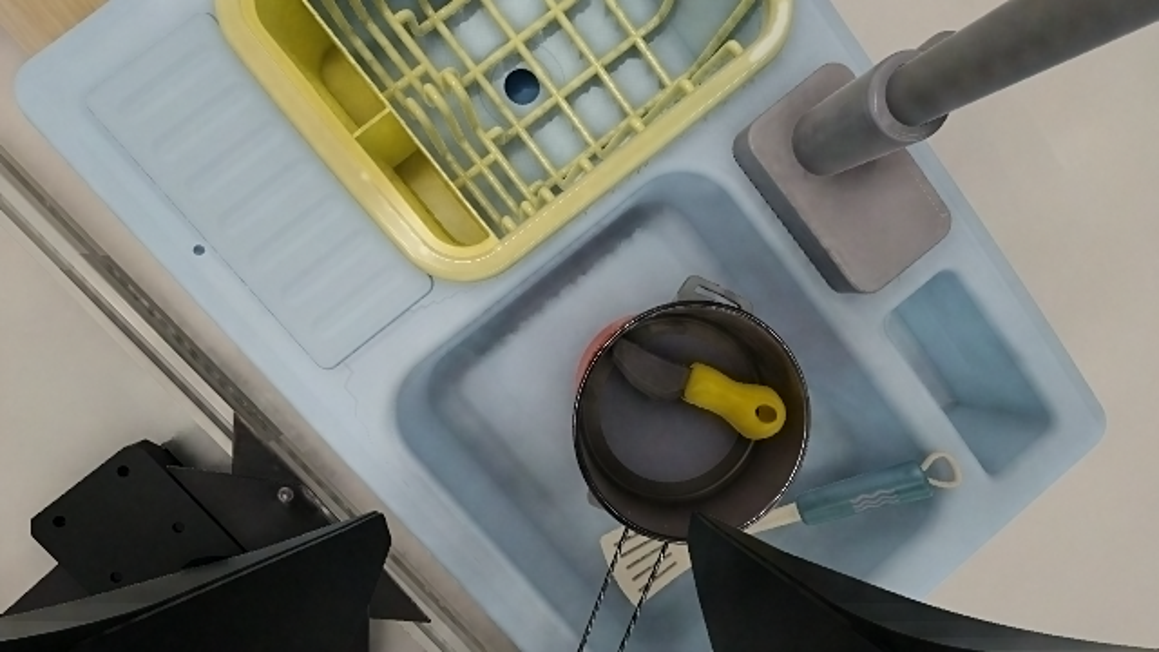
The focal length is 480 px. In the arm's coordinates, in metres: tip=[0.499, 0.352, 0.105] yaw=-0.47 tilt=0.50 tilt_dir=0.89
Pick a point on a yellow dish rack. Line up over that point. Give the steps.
Yellow dish rack: pixel (386, 185)
Where the gripper would land: (530, 401)
Gap right in the picture ≈ -0.055 m
Gap up in the picture ≈ 0.099 m
Picture right, in the arm's axes = (cos(yaw), sin(yaw)) = (cos(-0.47), sin(-0.47)) = (0.892, -0.453)
Picture up, in the arm's axes = (-sin(yaw), cos(yaw)) = (0.453, 0.892)
Move = gap right · picture right + gap up · picture up = -0.055 · (0.892, -0.453) + 0.099 · (0.453, 0.892) = (-0.004, 0.113) m
Goal = tip + move = (0.499, 0.352) + (-0.004, 0.113) = (0.495, 0.465) m
Length of the move = √((-0.004)² + 0.113²) = 0.113 m
Lined up to begin with (within 0.02 m)? 0.113 ≥ 0.02, so no
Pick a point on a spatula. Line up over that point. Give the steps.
Spatula: pixel (848, 498)
Where the gripper would land: (530, 401)
Gap right in the picture ≈ 0.148 m
Gap up in the picture ≈ -0.037 m
Picture right, in the arm's axes = (cos(yaw), sin(yaw)) = (cos(-0.47), sin(-0.47)) = (0.892, -0.453)
Picture up, in the arm's axes = (-sin(yaw), cos(yaw)) = (0.453, 0.892)
Move = gap right · picture right + gap up · picture up = 0.148 · (0.892, -0.453) + (-0.037) · (0.453, 0.892) = (0.115, -0.100) m
Goal = tip + move = (0.499, 0.352) + (0.115, -0.100) = (0.614, 0.252) m
Length of the move = √(0.115² + (-0.100)²) = 0.152 m
Lined up to begin with (within 0.02 m)? 0.152 ≥ 0.02, so no
